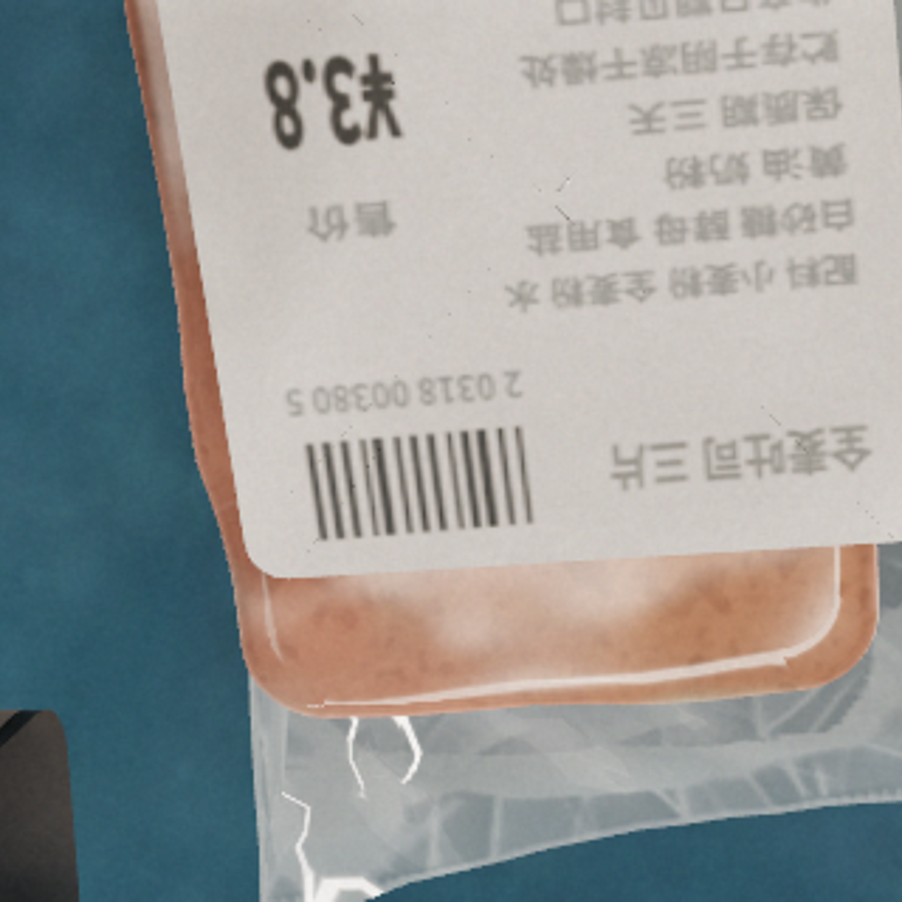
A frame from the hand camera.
how far to the spot at (128, 827) from the fingertips Answer: 108 mm
How distant is the spot at (480, 641) from the gripper fingertips? Answer: 36 mm
How far apart are the jaw tips and the spot at (21, 136)? Answer: 118 mm
